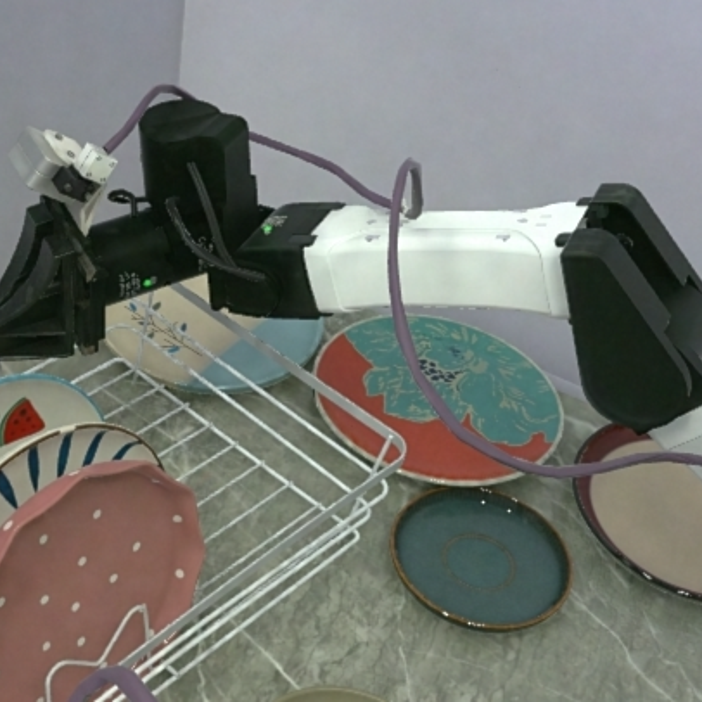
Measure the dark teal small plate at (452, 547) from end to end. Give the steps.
Physical size ≈ 14.1 cm
Opposite edges: (396, 517), (564, 601)
Size in pixels = √((564 - 396)² + (601 - 517)²) = 188 px
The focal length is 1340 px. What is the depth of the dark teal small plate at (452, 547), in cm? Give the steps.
Distance = focal length × physical size / size in pixels = 1340 × 14.1 / 188 = 100.5 cm
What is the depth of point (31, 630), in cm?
81.9
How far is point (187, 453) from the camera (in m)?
1.097
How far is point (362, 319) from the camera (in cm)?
126.4
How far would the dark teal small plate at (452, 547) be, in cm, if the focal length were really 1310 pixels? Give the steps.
Distance = focal length × physical size / size in pixels = 1310 × 14.1 / 188 = 98.2 cm
